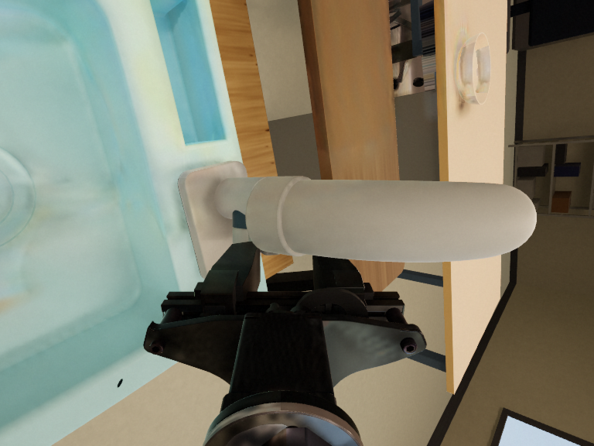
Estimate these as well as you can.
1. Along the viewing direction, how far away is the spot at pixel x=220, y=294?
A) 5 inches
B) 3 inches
A
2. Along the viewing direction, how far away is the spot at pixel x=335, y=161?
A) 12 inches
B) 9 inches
A
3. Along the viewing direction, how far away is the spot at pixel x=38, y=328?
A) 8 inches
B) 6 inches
A
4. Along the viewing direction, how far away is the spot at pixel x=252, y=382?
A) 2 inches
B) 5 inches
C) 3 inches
C
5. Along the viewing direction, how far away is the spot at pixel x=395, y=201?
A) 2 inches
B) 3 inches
B
